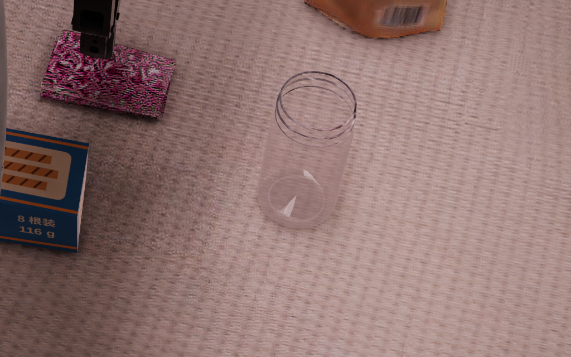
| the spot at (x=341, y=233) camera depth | 1.27 metres |
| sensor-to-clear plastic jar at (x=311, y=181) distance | 1.22 metres |
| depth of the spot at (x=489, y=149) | 1.34 metres |
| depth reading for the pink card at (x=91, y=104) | 1.31 metres |
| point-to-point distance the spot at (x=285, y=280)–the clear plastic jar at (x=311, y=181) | 0.07 metres |
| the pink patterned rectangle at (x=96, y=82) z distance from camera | 1.32 metres |
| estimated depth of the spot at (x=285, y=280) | 1.24 metres |
